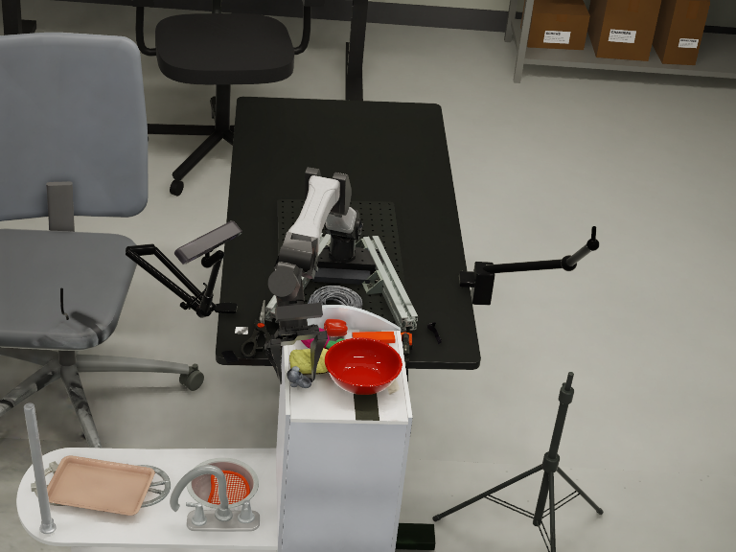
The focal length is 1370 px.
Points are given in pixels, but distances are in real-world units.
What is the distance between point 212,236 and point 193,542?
2.163 feet

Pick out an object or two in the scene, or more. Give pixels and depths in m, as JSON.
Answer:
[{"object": "red bowl", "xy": [376, 372], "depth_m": 2.865}, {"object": "tray", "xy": [131, 488], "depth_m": 3.035}, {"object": "light stand", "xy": [566, 388], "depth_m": 3.274}]

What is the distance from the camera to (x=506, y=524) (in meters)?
3.689

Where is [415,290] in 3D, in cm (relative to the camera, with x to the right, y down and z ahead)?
(11.5, 3.6, 333.1)

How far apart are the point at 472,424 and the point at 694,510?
2.198ft

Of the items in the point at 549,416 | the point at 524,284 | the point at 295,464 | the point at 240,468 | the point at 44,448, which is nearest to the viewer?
the point at 295,464

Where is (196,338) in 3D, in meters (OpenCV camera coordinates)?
(-0.528, 0.194, 4.235)

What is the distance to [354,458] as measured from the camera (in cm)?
281.8

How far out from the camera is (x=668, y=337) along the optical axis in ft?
14.579

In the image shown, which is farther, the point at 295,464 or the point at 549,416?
the point at 549,416

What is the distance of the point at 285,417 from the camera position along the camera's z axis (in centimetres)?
276.7

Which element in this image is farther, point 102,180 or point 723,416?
point 723,416

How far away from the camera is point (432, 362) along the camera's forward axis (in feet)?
10.228

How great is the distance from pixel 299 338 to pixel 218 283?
1766 mm

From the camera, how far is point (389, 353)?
9.382 ft

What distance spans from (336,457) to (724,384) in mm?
1868

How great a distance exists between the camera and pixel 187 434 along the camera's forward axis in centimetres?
387.5

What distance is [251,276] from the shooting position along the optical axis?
3332 mm
